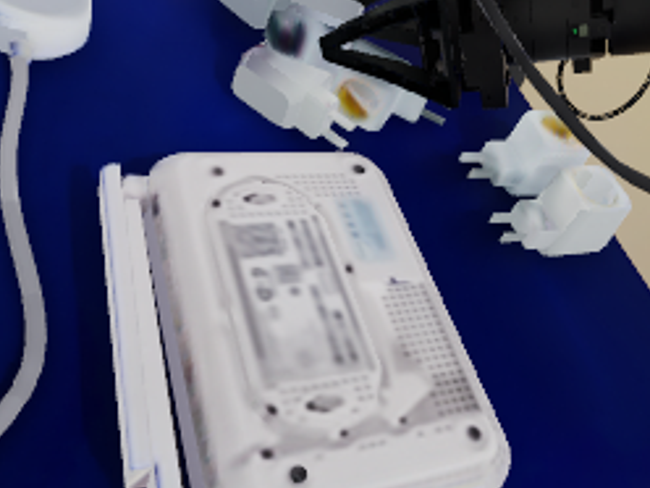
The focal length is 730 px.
the point at column 491, row 426 or the point at column 617, row 211 nearer to camera
Answer in JSON.
Answer: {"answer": "point at column 491, row 426"}
depth from camera for the point at column 297, row 434
Give it in centimetres. Answer in JSON.
Answer: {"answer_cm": 26.5}
In terms of distance from the camera, by what margin does the point at column 583, row 24 exceed the point at column 224, row 276? Give it in centimetres. Answer in JSON.
Answer: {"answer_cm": 5.5}
In this picture, how far from the camera is the point at column 38, row 32? Give it in centimetres. Answer in JSON.
Answer: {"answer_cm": 39.0}
Camera distance of the point at column 344, row 74? Give it in centimetres. Answer in JSON.
Answer: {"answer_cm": 42.7}
In three-dimensional space, how far apart are the point at column 583, row 24 and the point at column 617, row 211? Give it in centimetres. Answer in JSON.
Answer: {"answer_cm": 10.4}
